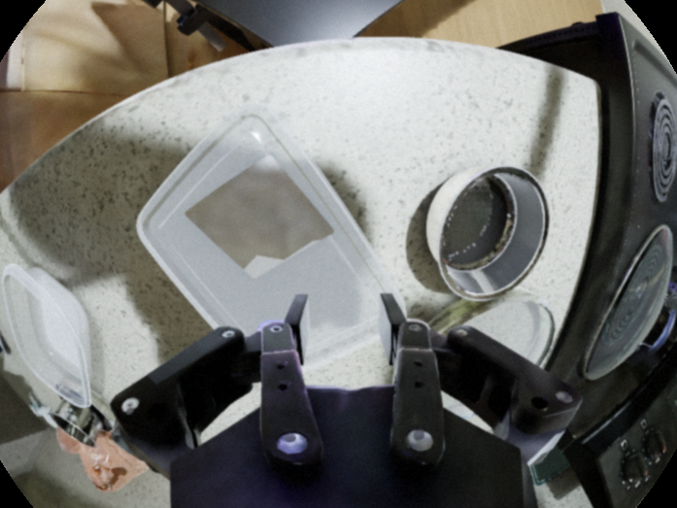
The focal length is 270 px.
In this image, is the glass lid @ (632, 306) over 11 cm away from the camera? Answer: Yes
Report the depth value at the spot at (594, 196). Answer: 21.8 cm
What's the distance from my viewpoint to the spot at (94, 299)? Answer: 20.8 cm
